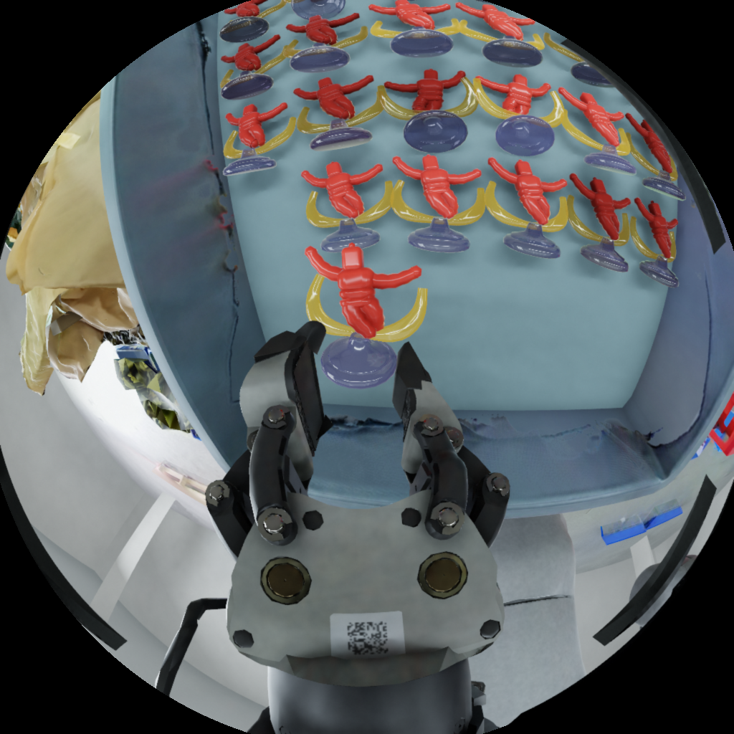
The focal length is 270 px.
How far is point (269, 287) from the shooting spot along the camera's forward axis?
0.203 metres

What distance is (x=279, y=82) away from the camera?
0.340 ft

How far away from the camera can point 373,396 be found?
0.244 metres

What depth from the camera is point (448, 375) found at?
21.4 cm

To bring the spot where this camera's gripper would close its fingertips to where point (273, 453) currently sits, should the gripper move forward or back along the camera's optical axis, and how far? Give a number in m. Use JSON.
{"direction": "back", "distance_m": 0.066}

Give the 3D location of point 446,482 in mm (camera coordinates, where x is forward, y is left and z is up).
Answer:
(63, -21, -30)

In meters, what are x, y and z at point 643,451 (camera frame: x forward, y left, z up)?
(0.140, -0.256, -0.079)

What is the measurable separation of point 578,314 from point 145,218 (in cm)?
30.3

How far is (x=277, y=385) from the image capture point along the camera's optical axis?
0.272ft

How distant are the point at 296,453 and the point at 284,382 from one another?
0.026 m

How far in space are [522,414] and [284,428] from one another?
0.719 ft

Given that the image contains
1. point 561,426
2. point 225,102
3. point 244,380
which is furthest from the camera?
point 561,426

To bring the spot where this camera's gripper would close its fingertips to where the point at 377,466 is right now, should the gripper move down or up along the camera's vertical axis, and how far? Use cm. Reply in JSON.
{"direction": "down", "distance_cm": 8.3}

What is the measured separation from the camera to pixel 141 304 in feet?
0.372

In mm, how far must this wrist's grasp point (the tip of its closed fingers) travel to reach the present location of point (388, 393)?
112

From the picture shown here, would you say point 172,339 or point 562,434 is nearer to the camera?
point 172,339

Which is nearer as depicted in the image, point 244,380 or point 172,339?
point 244,380

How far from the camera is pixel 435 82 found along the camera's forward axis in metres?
0.088

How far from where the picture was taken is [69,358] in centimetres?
23.3

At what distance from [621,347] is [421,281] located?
19.3 cm

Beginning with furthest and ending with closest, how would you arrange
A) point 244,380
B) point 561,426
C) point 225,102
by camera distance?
point 561,426
point 225,102
point 244,380

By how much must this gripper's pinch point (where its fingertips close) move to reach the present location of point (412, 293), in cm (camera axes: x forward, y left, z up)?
(5.0, -3.6, 4.7)

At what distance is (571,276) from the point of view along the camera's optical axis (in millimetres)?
144

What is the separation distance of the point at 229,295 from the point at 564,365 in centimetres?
28.1

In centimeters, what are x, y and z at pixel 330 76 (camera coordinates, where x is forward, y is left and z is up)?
(10.0, 2.5, 19.7)

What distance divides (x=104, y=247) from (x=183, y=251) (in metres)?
0.121

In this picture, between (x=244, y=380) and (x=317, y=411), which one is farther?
(x=317, y=411)
